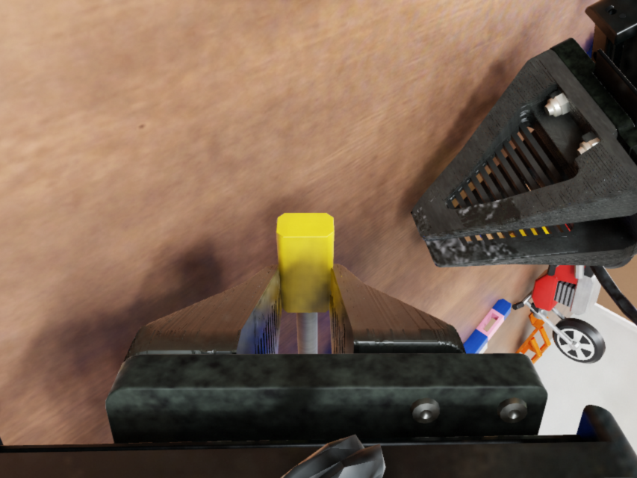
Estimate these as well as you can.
> At what distance from the camera does the pin at (x=308, y=264) appear?
1) 98 mm 2) 160 mm 3) 261 mm
2
> Is the spot at pixel (x=505, y=87) or the post at (x=499, y=314) the nearer one?
1) the spot at pixel (x=505, y=87) 2) the post at (x=499, y=314)
1
> Camera distance of the motorbike at (x=555, y=284)?
1) 311 mm 2) 509 mm
2
> From the camera, how far is the spot at pixel (x=138, y=352)?
1) 95 mm 2) 46 mm 3) 195 mm 4) 23 mm
1
> Camera distance of the spot at pixel (x=634, y=169)?
1) 123 mm 2) 182 mm 3) 57 mm 4) 84 mm
2
